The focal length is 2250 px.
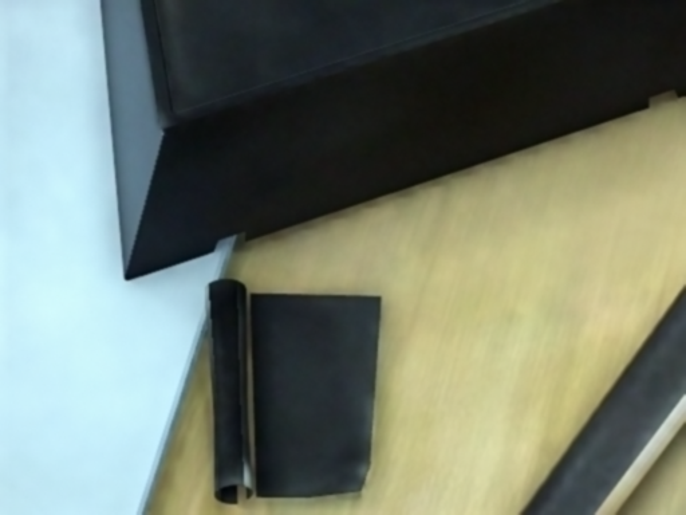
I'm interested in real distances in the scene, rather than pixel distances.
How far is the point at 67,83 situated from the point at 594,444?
0.505 feet

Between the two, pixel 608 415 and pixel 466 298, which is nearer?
pixel 608 415

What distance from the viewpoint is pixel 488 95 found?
1.624 ft

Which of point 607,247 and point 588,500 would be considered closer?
point 588,500

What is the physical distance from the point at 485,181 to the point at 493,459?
7.0cm

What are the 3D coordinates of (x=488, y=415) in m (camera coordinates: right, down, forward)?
(0.031, 0.034, 0.487)

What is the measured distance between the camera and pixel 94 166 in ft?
1.69

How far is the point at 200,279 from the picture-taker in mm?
500

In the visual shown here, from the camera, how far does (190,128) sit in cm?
46.3

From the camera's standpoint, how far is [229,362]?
1.584 feet

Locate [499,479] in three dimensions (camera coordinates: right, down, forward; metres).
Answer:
(0.033, 0.047, 0.479)

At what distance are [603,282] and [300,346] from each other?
0.07 meters

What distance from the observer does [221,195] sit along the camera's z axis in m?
0.49

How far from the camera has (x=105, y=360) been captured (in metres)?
0.49

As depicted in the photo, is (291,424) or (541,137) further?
(541,137)

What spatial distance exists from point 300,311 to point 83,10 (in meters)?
0.10

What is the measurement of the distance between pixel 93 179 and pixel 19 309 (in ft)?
0.12

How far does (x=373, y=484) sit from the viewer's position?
0.48 meters

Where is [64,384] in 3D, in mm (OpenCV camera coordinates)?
(-60, 27, 488)

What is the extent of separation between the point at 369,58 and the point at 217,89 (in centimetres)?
3.2

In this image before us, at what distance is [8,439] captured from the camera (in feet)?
1.58
